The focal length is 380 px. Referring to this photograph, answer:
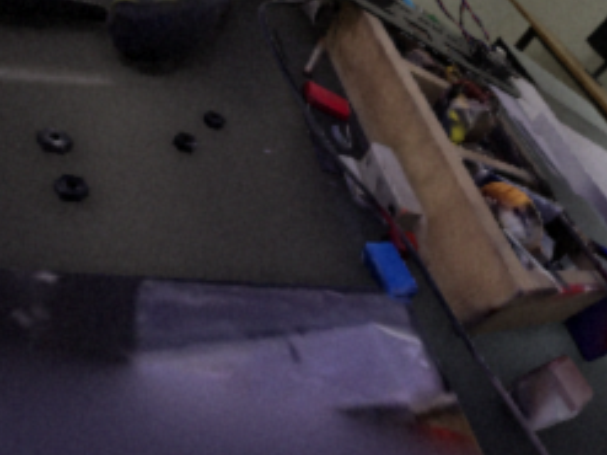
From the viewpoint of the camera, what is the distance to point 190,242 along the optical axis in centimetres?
15.5

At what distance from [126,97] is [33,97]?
3.1 centimetres

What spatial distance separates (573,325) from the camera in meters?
0.21

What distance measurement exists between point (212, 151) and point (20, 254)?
0.08 meters

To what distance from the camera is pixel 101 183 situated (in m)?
0.16

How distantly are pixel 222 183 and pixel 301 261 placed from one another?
48 millimetres

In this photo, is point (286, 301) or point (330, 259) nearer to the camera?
point (286, 301)

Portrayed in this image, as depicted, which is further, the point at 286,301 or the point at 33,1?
the point at 33,1

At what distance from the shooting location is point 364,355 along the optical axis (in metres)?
0.14

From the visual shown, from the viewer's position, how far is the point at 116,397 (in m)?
0.11

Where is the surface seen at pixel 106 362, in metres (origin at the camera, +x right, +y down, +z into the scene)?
(-0.047, 0.037, 0.112)

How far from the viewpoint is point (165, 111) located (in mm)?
196

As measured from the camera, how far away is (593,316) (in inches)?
8.00

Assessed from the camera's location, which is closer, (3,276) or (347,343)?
(3,276)

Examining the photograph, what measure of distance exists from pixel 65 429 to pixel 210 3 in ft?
0.67

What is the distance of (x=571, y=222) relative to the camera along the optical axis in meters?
0.20

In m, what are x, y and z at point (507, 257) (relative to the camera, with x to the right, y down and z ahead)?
(0.097, 0.014, 0.157)
